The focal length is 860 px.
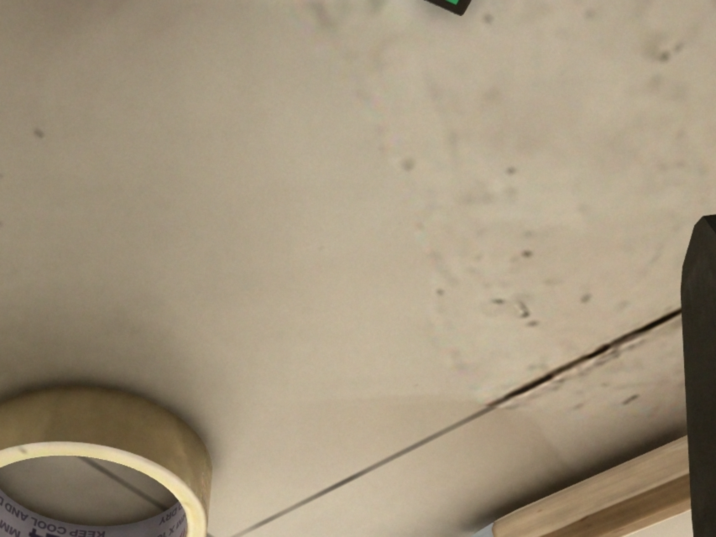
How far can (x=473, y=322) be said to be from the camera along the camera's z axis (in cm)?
29.1

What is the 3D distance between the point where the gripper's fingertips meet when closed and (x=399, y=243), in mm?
160

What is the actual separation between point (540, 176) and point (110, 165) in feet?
0.408

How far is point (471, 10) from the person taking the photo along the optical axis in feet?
0.721

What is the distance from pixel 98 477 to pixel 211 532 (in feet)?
0.186

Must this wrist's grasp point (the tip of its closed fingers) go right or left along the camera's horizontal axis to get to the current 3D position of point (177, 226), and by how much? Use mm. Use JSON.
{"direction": "left", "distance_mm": 52}

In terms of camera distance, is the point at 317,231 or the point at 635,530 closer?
the point at 317,231

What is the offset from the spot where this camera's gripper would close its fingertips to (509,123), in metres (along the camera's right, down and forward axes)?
(0.045, -0.045, 0.134)

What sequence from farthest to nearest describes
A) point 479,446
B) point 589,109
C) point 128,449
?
point 479,446
point 128,449
point 589,109

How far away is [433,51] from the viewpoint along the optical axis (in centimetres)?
22.6

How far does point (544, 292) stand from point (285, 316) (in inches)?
3.37

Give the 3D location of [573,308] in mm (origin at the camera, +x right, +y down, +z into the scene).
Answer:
(72, 13, 289)

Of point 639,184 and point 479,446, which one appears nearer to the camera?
point 639,184

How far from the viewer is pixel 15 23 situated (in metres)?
0.215

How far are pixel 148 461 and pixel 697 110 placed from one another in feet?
0.667

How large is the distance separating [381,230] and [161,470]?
11.2 cm

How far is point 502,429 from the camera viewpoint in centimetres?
32.7

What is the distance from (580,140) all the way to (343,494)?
0.177 m

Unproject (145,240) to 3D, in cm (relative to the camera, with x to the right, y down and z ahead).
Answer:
(-6.4, -0.9, 26.0)

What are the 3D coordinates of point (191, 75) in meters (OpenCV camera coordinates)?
(-0.044, -0.051, 0.226)

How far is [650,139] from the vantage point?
0.248 m

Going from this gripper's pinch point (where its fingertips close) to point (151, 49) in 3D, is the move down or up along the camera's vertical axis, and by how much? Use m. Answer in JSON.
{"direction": "up", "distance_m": 0.061}

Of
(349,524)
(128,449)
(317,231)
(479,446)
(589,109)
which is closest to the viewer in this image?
(589,109)

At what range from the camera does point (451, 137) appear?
9.59 inches

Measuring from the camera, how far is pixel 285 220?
0.848 feet

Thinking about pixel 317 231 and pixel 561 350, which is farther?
pixel 561 350

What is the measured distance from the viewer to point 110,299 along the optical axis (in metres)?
0.274
